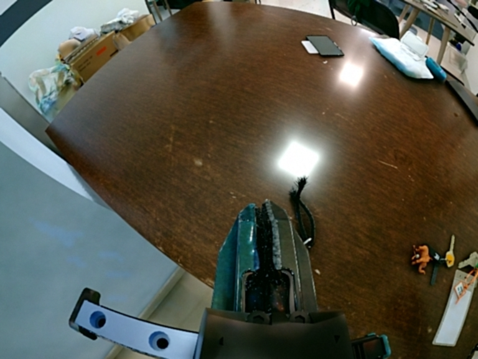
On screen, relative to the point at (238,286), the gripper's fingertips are higher.
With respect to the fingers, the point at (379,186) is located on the right.
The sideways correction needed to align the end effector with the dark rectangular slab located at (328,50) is 16.4 cm right.
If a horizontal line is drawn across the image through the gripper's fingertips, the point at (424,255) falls below it.
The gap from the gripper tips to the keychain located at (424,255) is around 24.9 cm.
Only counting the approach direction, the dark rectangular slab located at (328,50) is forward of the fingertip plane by 39.2 cm.
